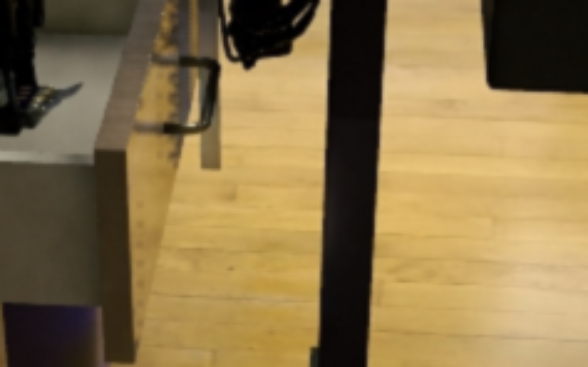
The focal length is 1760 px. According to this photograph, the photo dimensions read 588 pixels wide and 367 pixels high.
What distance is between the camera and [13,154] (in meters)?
1.049

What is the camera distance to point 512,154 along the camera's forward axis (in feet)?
8.704

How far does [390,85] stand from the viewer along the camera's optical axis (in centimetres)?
284.1

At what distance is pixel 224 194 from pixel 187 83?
121.3cm

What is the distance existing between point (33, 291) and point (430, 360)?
1171mm

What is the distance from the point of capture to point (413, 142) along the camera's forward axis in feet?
8.795

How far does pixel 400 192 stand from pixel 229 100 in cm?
37.6

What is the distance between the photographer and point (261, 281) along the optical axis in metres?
2.348

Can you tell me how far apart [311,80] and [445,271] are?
581 millimetres

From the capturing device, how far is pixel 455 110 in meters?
2.772

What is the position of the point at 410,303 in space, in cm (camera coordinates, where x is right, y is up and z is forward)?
(15.3, -15.7, 230.8)

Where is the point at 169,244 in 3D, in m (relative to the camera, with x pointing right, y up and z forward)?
(-0.171, -0.084, 2.423)

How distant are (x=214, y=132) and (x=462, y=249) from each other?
106.8 cm

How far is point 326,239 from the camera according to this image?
1.547m

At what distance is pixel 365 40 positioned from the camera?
56.93 inches

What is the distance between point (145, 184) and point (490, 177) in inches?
60.89

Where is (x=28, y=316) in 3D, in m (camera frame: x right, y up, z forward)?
(-0.298, -0.149, 1.970)

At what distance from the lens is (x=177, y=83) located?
1.260 metres
